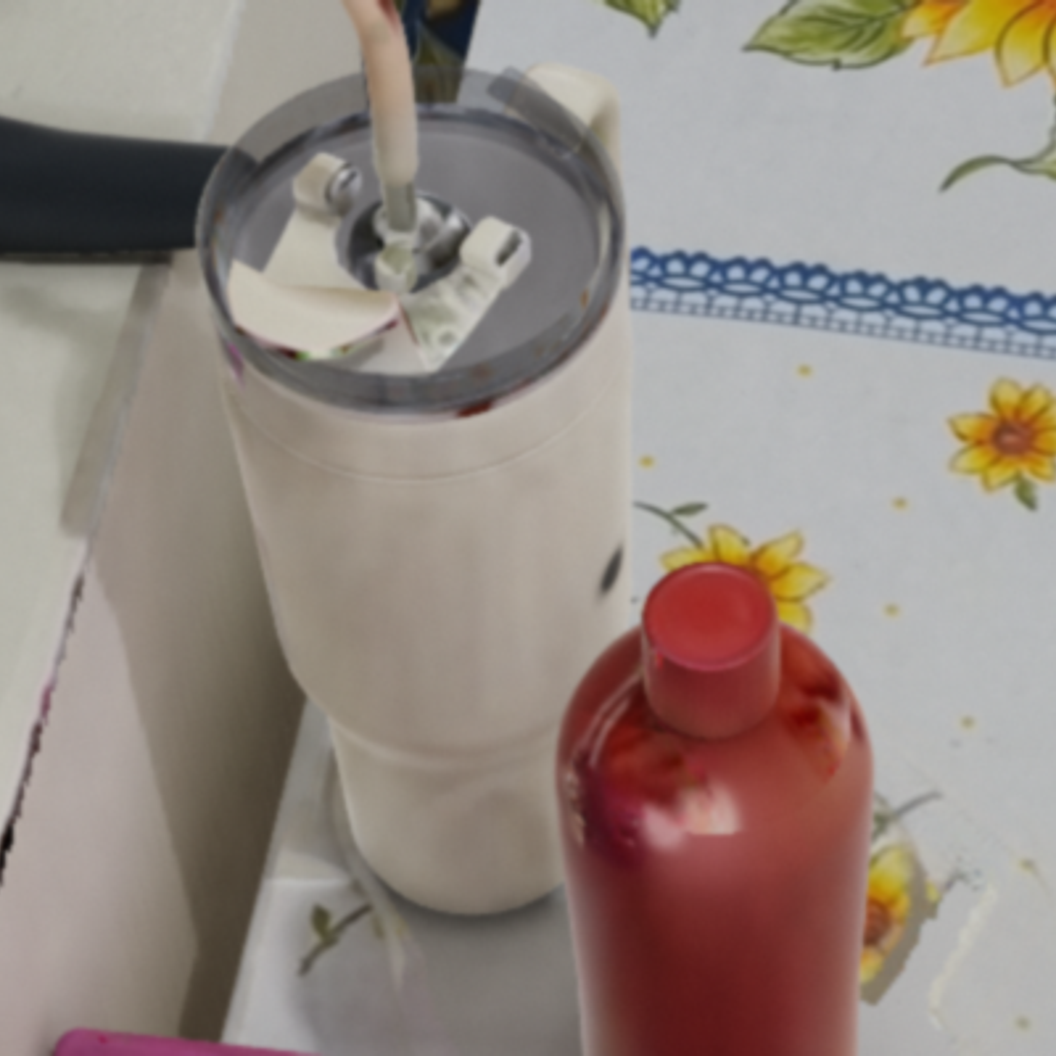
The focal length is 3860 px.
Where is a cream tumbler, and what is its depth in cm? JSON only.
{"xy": [476, 611], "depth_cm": 98.3}
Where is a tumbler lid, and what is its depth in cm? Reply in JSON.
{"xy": [529, 170], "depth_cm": 97.1}
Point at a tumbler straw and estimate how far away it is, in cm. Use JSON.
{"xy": [399, 167], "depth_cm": 91.5}
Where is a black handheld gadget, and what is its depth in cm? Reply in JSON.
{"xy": [154, 188], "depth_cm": 106.8}
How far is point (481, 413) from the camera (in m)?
0.922
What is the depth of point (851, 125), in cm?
131.0
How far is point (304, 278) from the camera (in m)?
0.939
